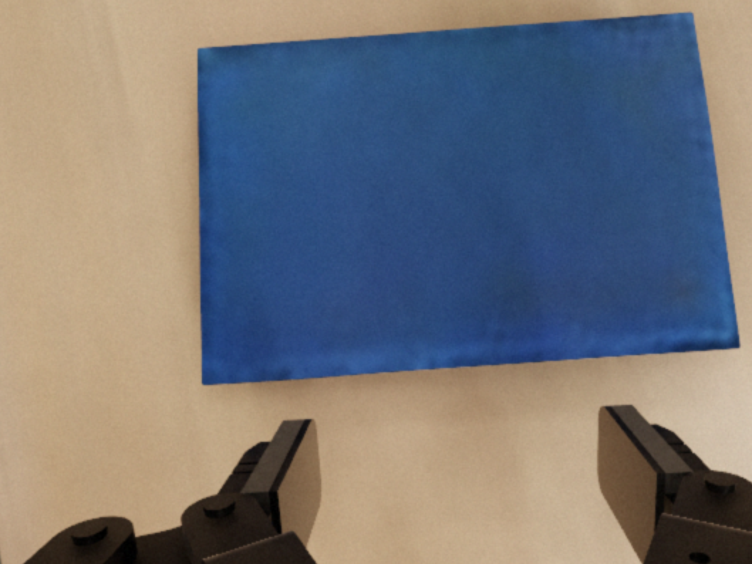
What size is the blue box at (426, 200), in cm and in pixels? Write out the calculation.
Actual span ≈ 15.6 cm
Opposite edges: (199, 217), (717, 180)
Span in the image = sqrt((717 - 199)^2 + (217 - 180)^2) = 519 px
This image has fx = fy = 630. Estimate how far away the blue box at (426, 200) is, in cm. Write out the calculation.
Distance from the camera = focal length * actual span / span in the image = 630 * 15.6 / 519 = 18.9 cm
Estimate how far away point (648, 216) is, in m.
0.186
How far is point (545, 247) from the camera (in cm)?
18.6
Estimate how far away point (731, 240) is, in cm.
22.5
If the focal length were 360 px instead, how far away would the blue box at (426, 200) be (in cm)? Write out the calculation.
Distance from the camera = focal length * actual span / span in the image = 360 * 15.6 / 519 = 10.8 cm
